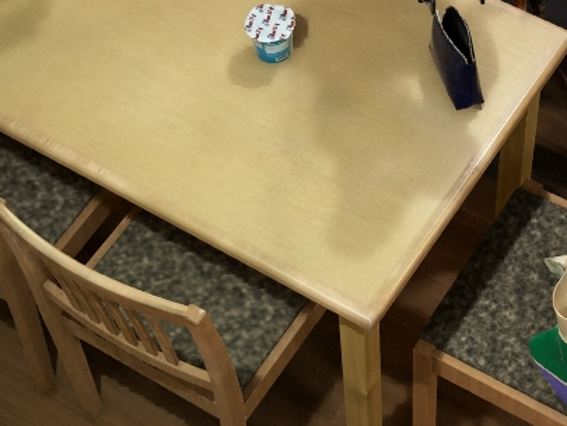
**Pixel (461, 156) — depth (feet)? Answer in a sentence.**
The camera is 9.7ft from pixel (461, 156).

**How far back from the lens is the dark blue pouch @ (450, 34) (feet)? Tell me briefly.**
Somewhere near 10.1ft.

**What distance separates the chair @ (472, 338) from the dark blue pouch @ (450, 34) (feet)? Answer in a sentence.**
It's about 2.0ft.

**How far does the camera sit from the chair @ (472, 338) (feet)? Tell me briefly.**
Estimated at 10.2ft.

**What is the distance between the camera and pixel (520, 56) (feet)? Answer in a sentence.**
It's 10.1ft away.

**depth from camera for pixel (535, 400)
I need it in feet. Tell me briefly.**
10.0ft or so.

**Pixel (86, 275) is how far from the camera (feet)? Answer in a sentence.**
I'd say 8.9ft.

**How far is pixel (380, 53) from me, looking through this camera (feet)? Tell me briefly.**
10.1ft.

